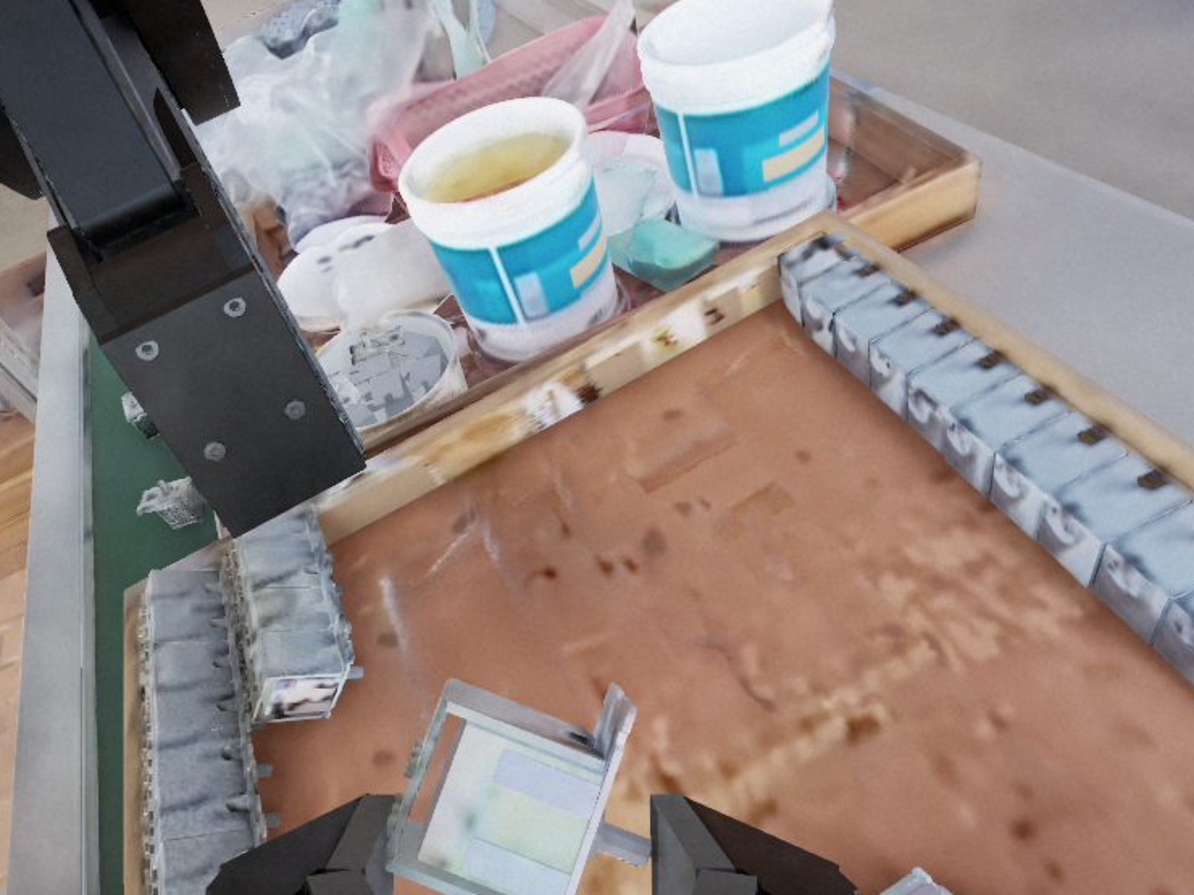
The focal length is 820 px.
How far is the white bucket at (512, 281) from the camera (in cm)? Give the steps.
Real span ≈ 11.0 cm
Opposite edges: (438, 263), (596, 193)
Apparent span = √((596 − 438)² + (263 − 193)²) = 173 px
Distance = focal length × real span / apparent span = 820 × 11.0 / 173 = 52.1 cm
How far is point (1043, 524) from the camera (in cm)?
28.7
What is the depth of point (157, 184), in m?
0.13
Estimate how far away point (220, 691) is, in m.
0.35
